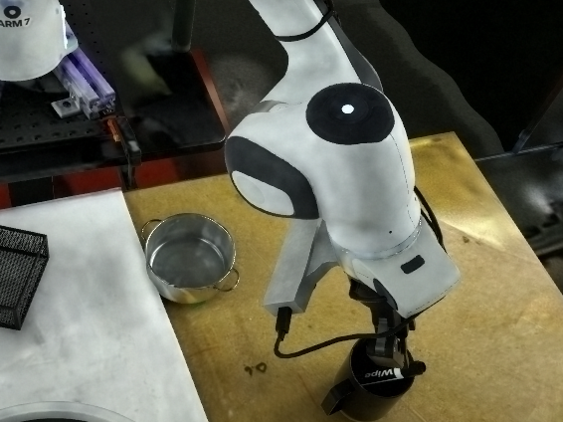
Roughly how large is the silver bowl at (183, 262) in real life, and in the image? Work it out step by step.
Actual span ≈ 12.6 cm
Opposite edges: (183, 213), (197, 302)
Span in the image = √((197 - 183)² + (302 - 213)²) = 90 px
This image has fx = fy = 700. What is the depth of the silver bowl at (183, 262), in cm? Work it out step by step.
Distance from the camera = focal length · actual span / span in the image = 700 · 12.6 / 90 = 98.0 cm
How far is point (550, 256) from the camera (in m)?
2.086
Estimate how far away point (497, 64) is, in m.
2.206
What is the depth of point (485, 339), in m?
1.009
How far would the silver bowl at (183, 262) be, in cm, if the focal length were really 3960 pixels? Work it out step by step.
Distance from the camera = focal length · actual span / span in the image = 3960 · 12.6 / 90 = 554.4 cm
